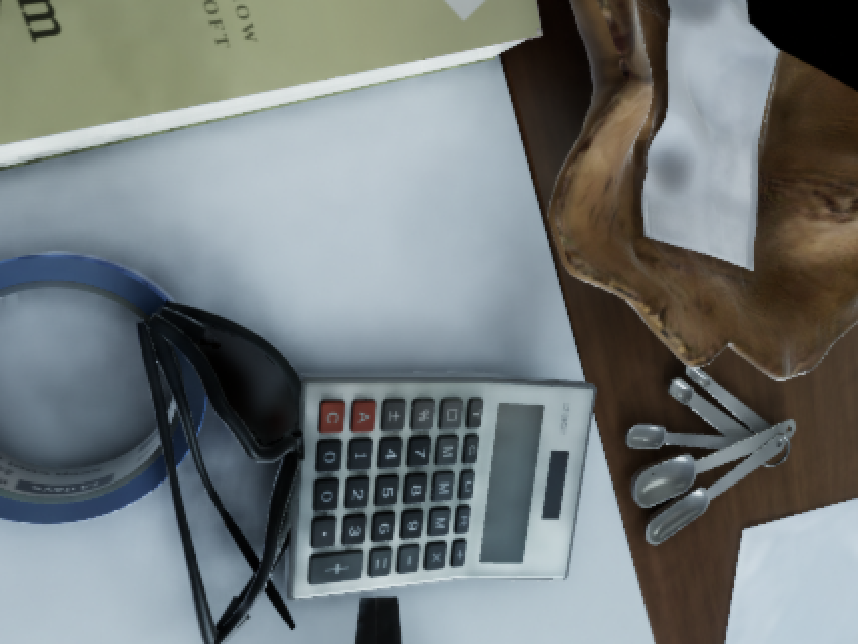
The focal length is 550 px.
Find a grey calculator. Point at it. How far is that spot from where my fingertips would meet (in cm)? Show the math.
Where the fingertips would meet: pixel (378, 628), depth ~ 16.7 cm
Grey calculator: pixel (409, 440), depth ~ 24.8 cm
Forward = object depth - fingertip depth = 24.8 - 16.7 = 8.1 cm
Right of the fingertips ~ 1.4 cm
Down from the fingertips ~ -4.1 cm
Distance = sqrt(forward**2 + right**2 + down**2) = sqrt(8.1**2 + 1.4**2 + (-4.1)**2) = 9.2 cm
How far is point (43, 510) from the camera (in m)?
0.190
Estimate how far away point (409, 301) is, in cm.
25.2
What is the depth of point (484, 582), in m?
0.298
